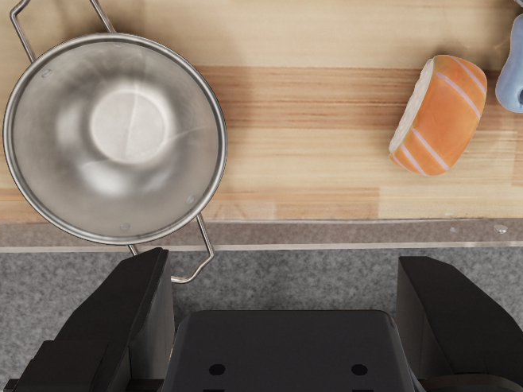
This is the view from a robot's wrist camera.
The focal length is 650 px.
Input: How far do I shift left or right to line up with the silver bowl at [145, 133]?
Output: 2.7 inches left or so.
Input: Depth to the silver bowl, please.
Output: Somewhere near 12.3 inches.
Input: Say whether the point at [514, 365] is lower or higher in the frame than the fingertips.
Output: In the frame, the point at [514, 365] appears lower than the fingertips.
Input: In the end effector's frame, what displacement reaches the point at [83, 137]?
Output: The gripper should go 3.8 inches left, 0.5 inches down and 6.3 inches forward.
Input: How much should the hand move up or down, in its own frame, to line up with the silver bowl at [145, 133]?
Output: You'd move 0.5 inches down.
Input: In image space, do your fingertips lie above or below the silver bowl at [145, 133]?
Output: The fingertips appear below the silver bowl at [145, 133] in the photo.
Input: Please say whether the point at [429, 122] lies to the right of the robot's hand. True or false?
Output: True
